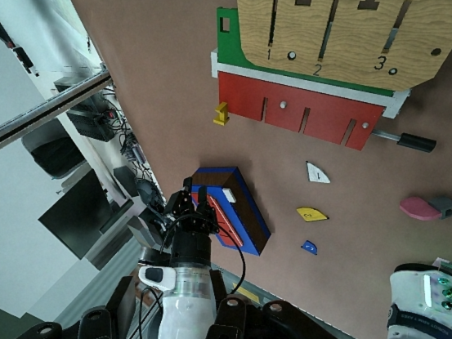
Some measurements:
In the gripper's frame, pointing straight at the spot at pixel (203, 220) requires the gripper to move down.
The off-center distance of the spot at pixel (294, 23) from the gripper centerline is 16.0 centimetres right.
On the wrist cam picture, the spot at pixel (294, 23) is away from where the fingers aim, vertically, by 28.3 centimetres up.
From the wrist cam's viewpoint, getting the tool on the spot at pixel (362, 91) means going up.
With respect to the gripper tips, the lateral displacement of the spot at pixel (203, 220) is 4.1 centimetres right.
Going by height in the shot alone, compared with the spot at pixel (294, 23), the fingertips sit lower.
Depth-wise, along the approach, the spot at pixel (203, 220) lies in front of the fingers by 33.3 centimetres.
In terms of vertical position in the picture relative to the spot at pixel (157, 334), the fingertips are further up.
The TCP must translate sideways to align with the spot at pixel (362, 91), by 26.7 centimetres right.
